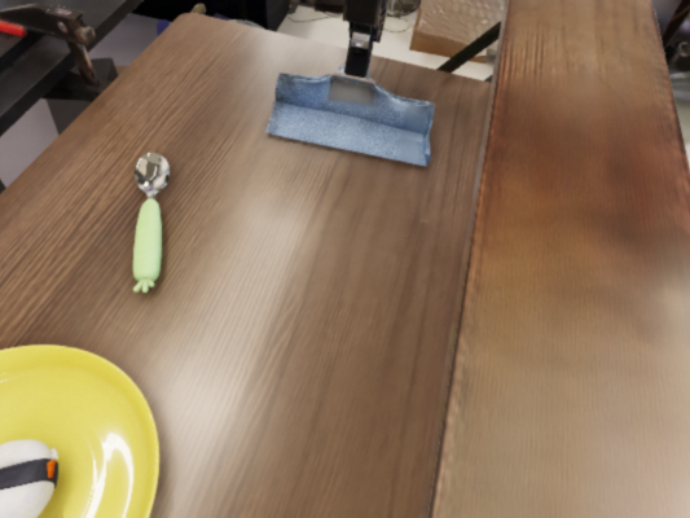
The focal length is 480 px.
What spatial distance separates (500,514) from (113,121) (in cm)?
49.8

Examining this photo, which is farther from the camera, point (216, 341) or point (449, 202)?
point (449, 202)

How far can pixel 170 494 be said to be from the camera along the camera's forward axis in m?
0.304

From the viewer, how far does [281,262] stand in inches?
16.31

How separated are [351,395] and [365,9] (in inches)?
13.15

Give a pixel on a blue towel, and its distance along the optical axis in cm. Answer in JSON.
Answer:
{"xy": [334, 118], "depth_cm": 51.0}

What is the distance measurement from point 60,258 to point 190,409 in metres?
0.178

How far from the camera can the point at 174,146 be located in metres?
0.487

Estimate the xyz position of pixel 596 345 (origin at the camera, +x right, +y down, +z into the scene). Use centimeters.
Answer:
(12.8, 4.4, 24.3)

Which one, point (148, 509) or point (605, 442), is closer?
point (605, 442)

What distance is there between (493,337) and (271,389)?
17.7 centimetres

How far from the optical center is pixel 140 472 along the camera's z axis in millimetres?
307

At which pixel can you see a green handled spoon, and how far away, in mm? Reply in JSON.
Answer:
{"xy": [153, 171], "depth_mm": 456}

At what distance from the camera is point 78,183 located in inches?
17.65

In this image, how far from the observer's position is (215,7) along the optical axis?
1771 mm

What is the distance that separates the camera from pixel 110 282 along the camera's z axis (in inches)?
15.33

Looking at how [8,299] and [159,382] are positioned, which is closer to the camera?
[159,382]

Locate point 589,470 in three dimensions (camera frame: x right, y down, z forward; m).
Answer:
(0.106, 0.091, 0.207)

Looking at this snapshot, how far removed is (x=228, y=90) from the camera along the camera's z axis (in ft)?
1.796
